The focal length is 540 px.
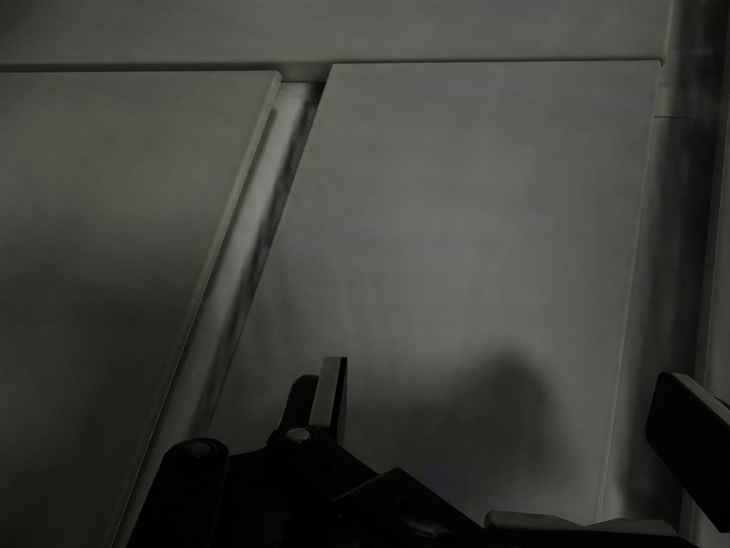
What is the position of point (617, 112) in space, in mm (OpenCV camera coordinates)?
(106, -68, 229)

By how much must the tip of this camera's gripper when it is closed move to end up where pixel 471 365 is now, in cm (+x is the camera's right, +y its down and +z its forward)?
(0.4, 0.5, 4.5)

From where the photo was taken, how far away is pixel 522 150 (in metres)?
0.24

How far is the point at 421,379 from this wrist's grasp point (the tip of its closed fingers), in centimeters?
5.3

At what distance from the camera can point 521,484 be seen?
0.625ft

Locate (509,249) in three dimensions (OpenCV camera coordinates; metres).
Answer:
(0.059, -0.010, 0.222)

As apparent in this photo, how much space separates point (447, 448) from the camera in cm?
20.3

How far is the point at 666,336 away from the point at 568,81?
117 millimetres

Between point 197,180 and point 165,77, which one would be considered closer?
point 197,180

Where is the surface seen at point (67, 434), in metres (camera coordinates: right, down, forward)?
(-0.145, 0.078, 0.265)

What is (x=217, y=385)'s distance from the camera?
26.8 cm

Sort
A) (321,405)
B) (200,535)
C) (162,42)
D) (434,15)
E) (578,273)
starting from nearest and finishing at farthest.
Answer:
(200,535)
(321,405)
(578,273)
(434,15)
(162,42)

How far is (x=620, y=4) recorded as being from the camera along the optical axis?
0.25 m

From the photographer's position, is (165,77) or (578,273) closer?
(578,273)

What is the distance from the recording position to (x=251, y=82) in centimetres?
31.1

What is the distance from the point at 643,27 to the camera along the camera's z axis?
0.793 feet

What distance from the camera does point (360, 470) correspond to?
9.8 centimetres

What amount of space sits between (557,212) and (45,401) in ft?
0.86

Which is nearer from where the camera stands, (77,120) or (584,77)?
(584,77)

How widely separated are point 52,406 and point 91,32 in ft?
0.84

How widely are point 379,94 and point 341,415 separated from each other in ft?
0.62

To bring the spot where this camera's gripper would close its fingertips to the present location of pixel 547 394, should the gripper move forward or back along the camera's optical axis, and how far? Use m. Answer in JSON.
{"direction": "forward", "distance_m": 0.033}

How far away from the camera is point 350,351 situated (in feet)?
0.75

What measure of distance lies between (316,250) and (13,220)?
0.21 m

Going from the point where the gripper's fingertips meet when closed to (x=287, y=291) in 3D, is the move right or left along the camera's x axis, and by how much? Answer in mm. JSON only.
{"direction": "left", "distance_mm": 72}

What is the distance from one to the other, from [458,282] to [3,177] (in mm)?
310

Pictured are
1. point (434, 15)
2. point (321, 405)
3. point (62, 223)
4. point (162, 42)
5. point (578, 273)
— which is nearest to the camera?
point (321, 405)
